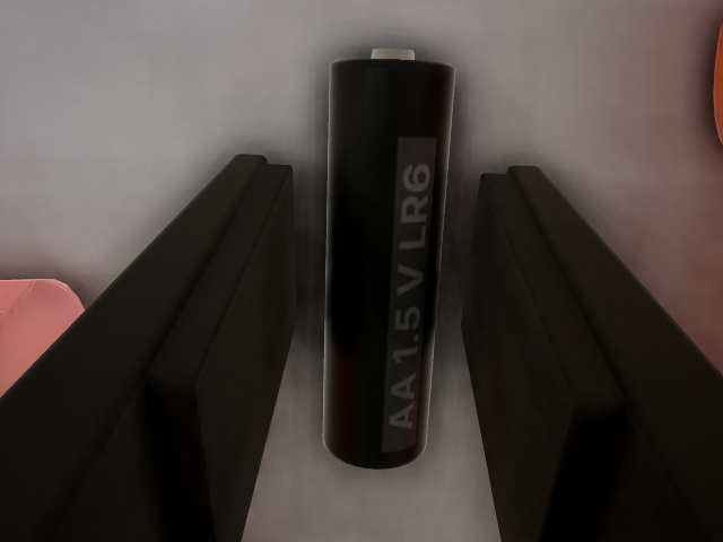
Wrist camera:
(1) For this image, determine the depth of the black battery seen at (367, 321). In centimeters, please. Reply in plain English.
Solution: I'd estimate 6.7 centimetres.
(2) Where along the depth axis is the point at (285, 244), counting from the camera in centimeters? Reply in plain English.
Solution: I'd say 6.7 centimetres.
(3) between the point at (153, 424) and the point at (429, 274) which is further from camera
Reply in plain English.
Solution: I'd go with the point at (429, 274).
(4) For the log: distance between the point at (153, 424) and the point at (371, 276) in centimeters? Reply in plain English.
Solution: 3.4 centimetres
